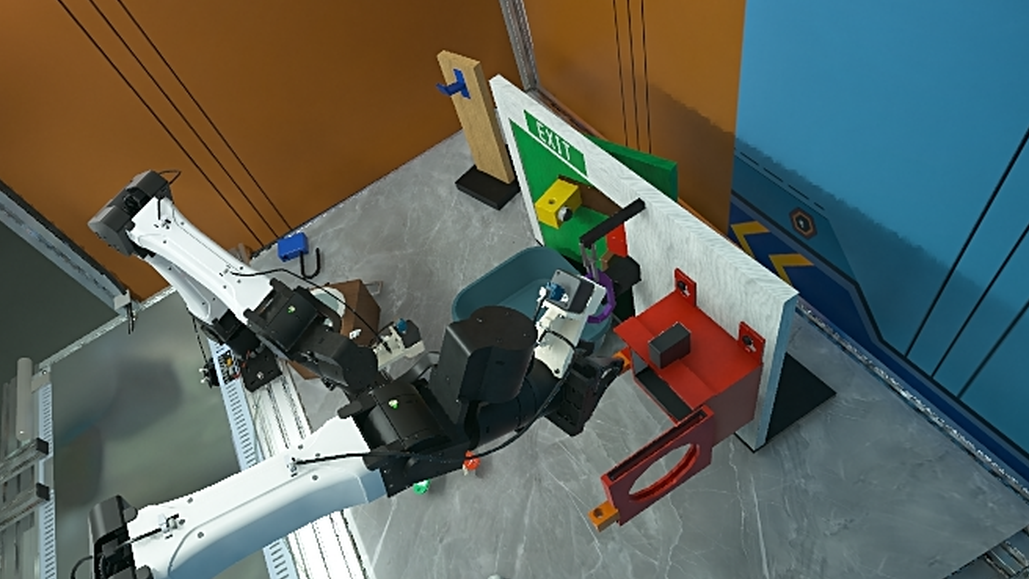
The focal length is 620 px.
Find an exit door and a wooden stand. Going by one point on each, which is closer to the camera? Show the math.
Exit door: pixel (607, 185), depth ≈ 69.8 cm
Wooden stand: pixel (466, 80), depth ≈ 100.9 cm
Compare the depths: 69.8 < 100.9
Closer to the camera: exit door
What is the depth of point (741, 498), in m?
0.76
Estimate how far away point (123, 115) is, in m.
1.09
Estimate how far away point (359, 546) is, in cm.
88.6
